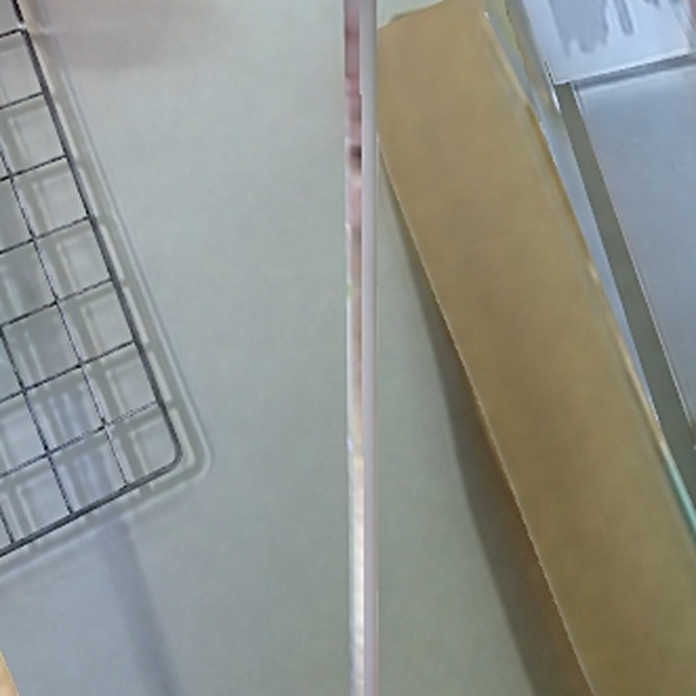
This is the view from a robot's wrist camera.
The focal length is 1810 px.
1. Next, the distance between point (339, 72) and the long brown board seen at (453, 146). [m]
0.12
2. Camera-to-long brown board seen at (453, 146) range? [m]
1.24
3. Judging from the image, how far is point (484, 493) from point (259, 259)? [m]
0.26
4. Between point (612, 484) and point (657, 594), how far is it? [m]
0.08
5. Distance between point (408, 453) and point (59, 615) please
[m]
0.29
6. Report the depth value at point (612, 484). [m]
1.27
